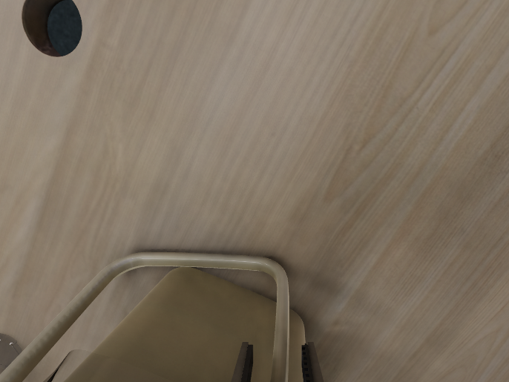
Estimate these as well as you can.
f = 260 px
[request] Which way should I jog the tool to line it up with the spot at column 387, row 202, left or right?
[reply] right
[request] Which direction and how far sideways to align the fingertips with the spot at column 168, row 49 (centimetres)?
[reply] left by 8.6 centimetres
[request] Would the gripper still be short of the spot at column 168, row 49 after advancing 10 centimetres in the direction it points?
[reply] nope
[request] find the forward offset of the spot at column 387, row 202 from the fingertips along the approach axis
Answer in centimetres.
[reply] 6.1 centimetres
